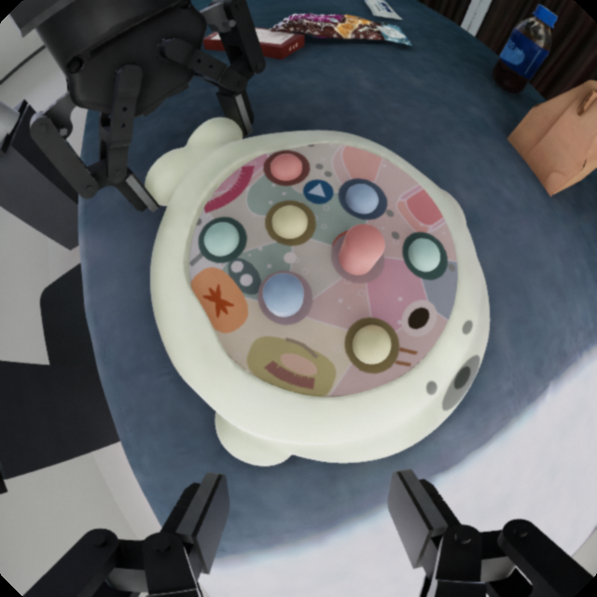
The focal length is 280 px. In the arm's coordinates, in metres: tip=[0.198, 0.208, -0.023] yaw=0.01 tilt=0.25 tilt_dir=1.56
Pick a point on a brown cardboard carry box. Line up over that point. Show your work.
Brown cardboard carry box: pixel (573, 146)
Going straight down, the gripper lands at: (306, 457)
Error right in the image ≈ 0.267 m
Error up in the image ≈ 0.236 m
Image right, in the arm's axes = (cos(yaw), sin(yaw)) = (cos(0.01), sin(0.01)) = (1.000, 0.010)
Image up, in the arm's axes = (-sin(yaw), cos(yaw)) = (-0.010, 1.000)
Move = error right × image right + error up × image up = 0.267 × (1.000, 0.010) + 0.236 × (-0.010, 1.000) = (0.265, 0.239) m
New position = tip + move = (0.198, 0.208) + (0.265, 0.239) = (0.463, 0.447) m
Distance to move = √(0.265² + 0.239²) = 0.357 m
Lined up to begin with (within 0.02 m)? 0.357 ≥ 0.02, so no
